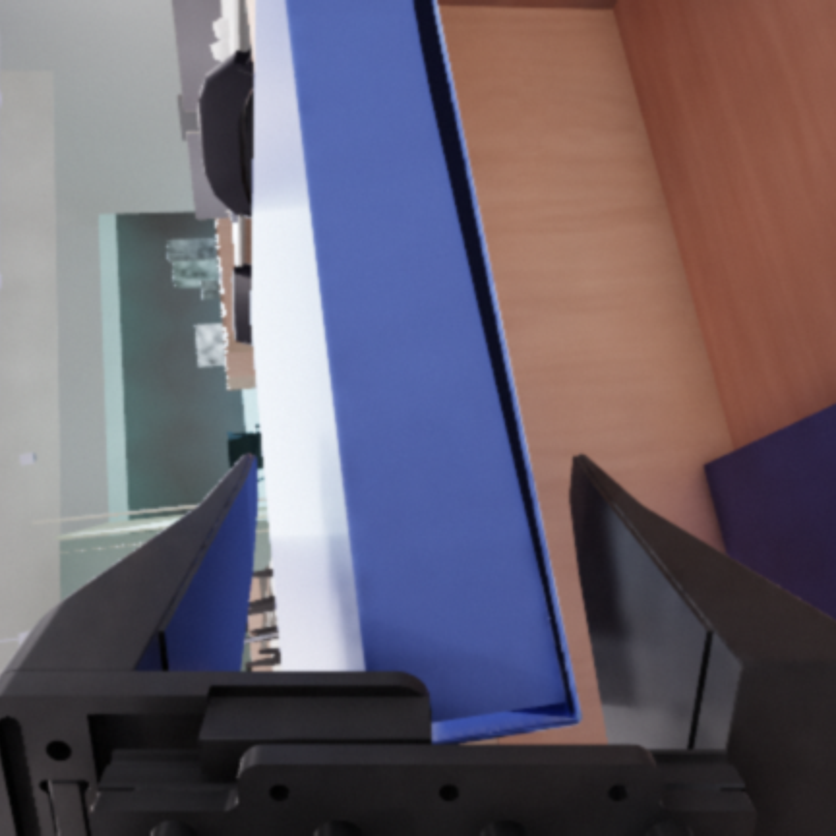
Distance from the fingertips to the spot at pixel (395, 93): 0.088 m.
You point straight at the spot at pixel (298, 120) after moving 0.026 m to the left and 0.079 m up.
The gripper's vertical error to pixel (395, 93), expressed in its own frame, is 0.085 m up.
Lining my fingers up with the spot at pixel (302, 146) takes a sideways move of 0.024 m to the left.
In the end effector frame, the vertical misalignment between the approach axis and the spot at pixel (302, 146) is 0.074 m up.
